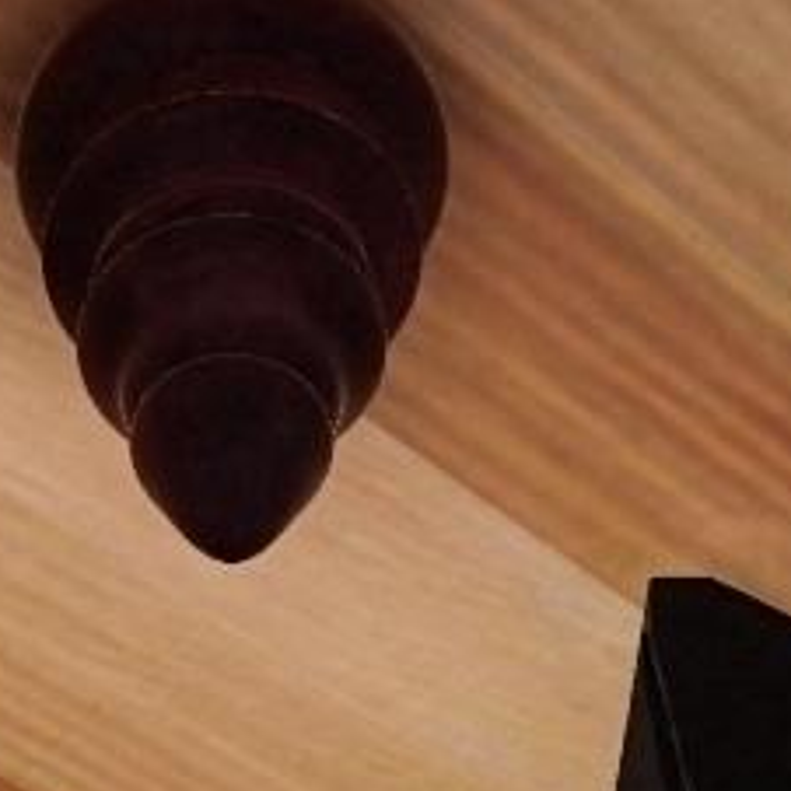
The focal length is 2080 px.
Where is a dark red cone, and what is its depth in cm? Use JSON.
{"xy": [201, 330], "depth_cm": 13.4}
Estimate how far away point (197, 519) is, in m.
0.128
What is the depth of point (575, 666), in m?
0.206
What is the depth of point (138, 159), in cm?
14.4
